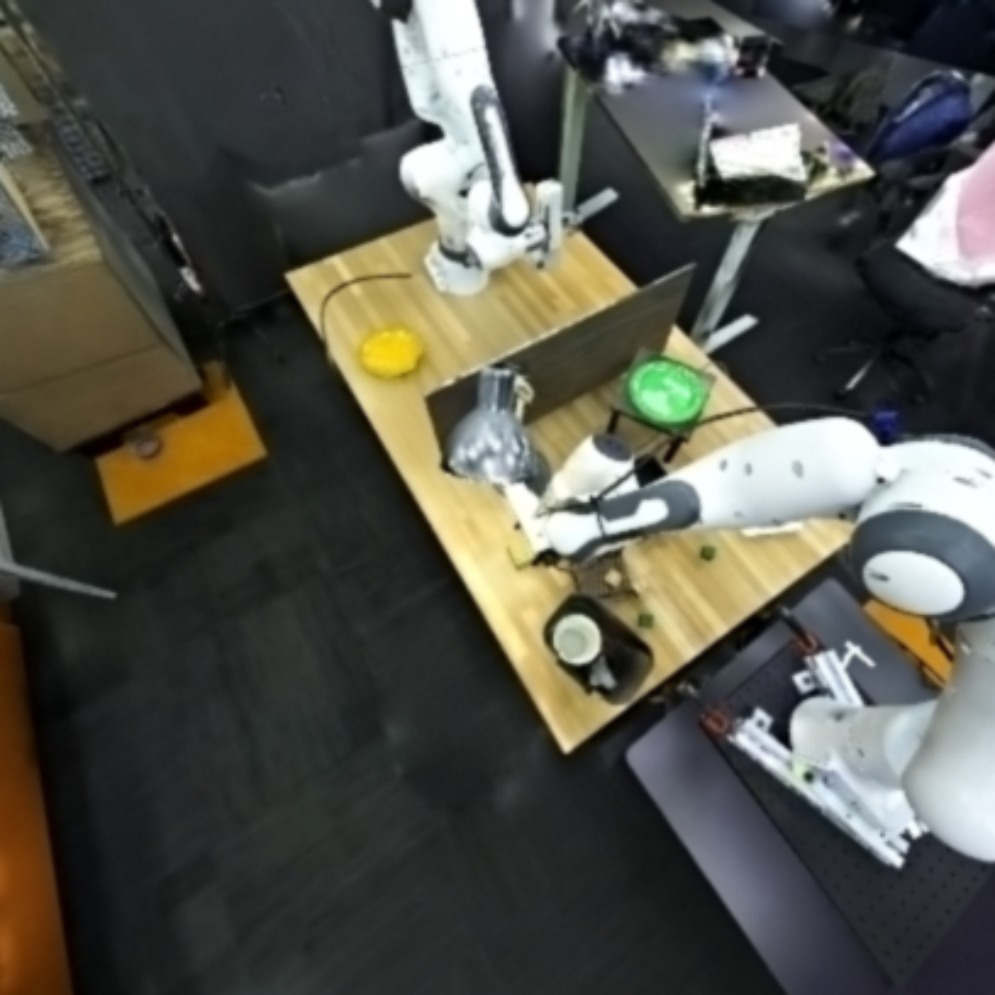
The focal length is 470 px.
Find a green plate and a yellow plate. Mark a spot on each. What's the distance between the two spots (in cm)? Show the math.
Green plate: pixel (657, 388), depth ≈ 110.3 cm
Yellow plate: pixel (381, 345), depth ≈ 132.3 cm
Gap across the image ≈ 73.6 cm
Depth gap = 132.3 − 110.3 = 22.0 cm
Distance = √(gap across the image² + depth gap²) = √(73.6² + 22.0²) = 76.8 cm
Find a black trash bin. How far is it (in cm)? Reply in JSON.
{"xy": [623, 645], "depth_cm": 92.8}
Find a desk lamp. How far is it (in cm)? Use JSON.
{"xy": [503, 464], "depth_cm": 67.2}
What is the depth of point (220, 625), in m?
1.688
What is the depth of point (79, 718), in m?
1.551
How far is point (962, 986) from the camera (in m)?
0.743
